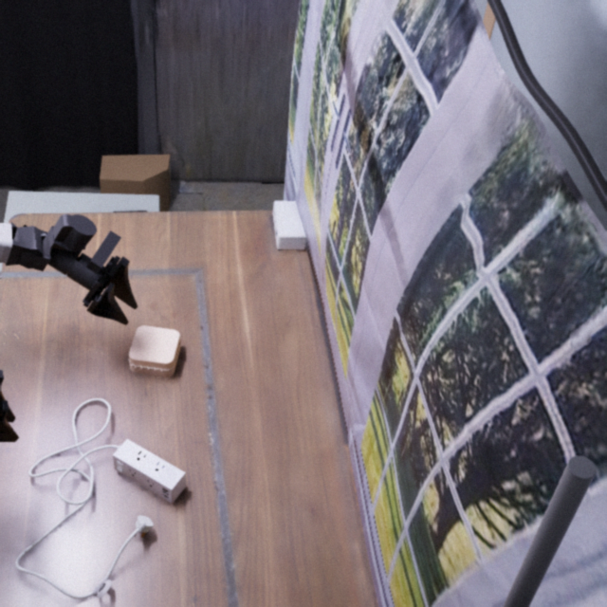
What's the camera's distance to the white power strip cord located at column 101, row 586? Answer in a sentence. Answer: The camera sees the white power strip cord located at column 101, row 586 at a depth of 5.0 ft.
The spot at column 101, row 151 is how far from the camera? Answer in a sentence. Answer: The distance from the camera to the spot at column 101, row 151 comes out to 11.3 ft.
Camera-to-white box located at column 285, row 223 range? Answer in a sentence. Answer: The camera sees the white box located at column 285, row 223 at a depth of 7.1 ft.
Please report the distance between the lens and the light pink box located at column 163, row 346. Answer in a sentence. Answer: The light pink box located at column 163, row 346 sits 6.1 ft from the camera.
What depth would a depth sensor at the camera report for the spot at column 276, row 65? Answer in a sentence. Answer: The spot at column 276, row 65 has a depth from the camera of 10.9 ft.
